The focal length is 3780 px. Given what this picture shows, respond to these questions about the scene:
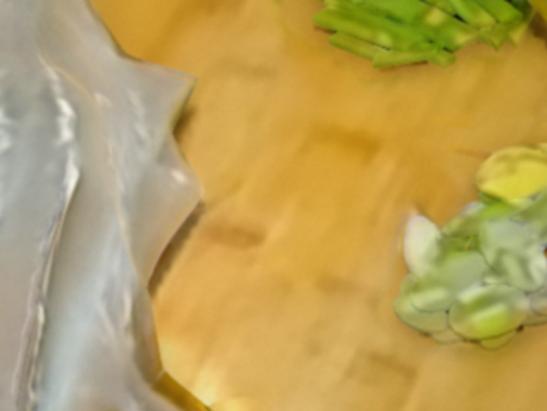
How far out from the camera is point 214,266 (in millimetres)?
1196

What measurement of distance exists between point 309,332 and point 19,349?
0.128m

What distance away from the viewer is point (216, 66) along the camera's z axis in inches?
49.10

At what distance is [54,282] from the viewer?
1.128 meters

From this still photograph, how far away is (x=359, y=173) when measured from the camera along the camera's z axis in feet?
3.968

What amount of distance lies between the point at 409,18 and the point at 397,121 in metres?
0.038

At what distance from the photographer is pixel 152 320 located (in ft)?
3.815

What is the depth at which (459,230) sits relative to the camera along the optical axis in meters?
1.178

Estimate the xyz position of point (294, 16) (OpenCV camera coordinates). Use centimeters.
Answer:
(0.7, -6.3, 125.5)

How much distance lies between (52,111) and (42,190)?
0.027 m

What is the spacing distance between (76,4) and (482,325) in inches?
6.61

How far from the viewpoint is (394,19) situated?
1238mm

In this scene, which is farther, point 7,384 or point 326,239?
point 326,239

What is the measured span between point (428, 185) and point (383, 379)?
0.246 ft

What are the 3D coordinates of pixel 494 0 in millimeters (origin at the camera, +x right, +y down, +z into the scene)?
(72, -67, 1232)

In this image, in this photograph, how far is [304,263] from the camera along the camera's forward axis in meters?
1.191

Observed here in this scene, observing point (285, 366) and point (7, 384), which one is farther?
point (285, 366)

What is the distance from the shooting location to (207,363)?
117.4 centimetres

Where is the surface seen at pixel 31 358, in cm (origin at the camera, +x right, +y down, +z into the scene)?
(-7.1, 4.5, 111.4)

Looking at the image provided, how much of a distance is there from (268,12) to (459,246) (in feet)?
0.407
